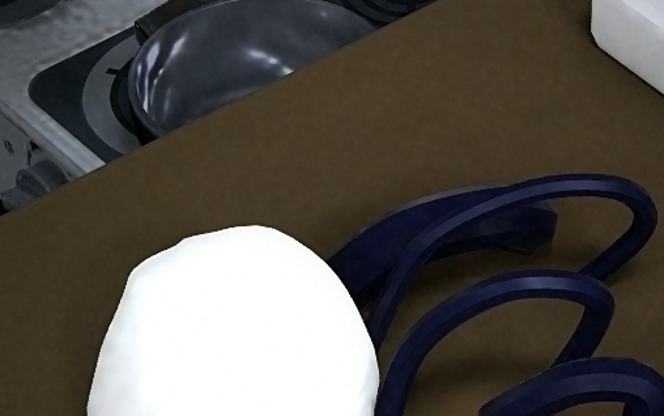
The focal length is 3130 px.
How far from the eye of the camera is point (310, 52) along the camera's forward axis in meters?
1.483

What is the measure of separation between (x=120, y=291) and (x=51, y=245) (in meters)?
0.023

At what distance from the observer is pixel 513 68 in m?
0.746

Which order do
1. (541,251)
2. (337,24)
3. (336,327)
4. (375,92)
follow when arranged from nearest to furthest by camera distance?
(336,327)
(541,251)
(375,92)
(337,24)

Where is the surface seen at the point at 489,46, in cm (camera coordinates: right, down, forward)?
(3.8, -3.9, 75.3)

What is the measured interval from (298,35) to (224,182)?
76.2cm

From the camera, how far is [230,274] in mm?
644

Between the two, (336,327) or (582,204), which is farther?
(582,204)

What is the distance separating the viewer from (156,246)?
0.704m

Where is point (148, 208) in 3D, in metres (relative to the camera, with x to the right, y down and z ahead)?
(-0.042, 0.000, 0.714)

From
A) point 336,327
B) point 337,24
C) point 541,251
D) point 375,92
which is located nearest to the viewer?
point 336,327

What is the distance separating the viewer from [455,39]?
0.756 meters

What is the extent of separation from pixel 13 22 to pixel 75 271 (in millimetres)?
869

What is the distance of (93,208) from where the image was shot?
0.715 meters

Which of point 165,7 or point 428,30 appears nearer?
point 428,30

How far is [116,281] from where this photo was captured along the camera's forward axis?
0.696 m

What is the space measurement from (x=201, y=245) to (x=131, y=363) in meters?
0.030

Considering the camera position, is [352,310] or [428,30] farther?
[428,30]

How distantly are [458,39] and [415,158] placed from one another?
0.045 m

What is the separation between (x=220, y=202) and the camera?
0.715 m

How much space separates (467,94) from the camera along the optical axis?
2.427ft

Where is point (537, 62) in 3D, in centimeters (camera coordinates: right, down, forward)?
(4.9, -3.5, 74.8)

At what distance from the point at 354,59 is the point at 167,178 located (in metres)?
0.060
